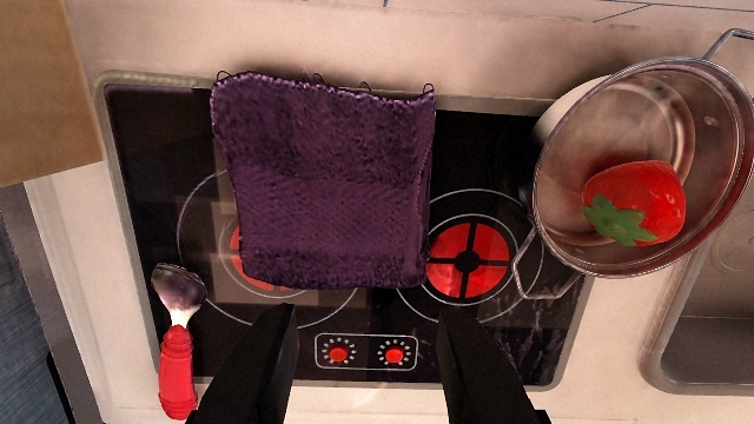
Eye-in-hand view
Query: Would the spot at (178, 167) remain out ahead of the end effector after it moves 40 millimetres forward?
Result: yes
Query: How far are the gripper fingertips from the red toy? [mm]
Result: 133 millimetres
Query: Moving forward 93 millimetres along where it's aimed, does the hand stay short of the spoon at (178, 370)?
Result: no
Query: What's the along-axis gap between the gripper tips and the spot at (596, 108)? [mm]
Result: 77 millimetres
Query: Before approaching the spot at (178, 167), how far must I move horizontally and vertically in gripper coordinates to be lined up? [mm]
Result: 102 millimetres to the left, 44 millimetres up
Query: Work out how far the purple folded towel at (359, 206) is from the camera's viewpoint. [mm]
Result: 169 millimetres
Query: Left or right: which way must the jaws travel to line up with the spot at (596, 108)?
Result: right
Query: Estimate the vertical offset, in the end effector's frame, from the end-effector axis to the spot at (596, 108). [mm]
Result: 73 millimetres up
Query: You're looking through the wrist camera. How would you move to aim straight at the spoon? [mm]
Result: 121 millimetres to the left, 79 millimetres down
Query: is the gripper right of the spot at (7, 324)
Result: yes
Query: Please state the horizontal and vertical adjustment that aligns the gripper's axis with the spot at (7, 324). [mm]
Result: 276 millimetres to the left, 85 millimetres down
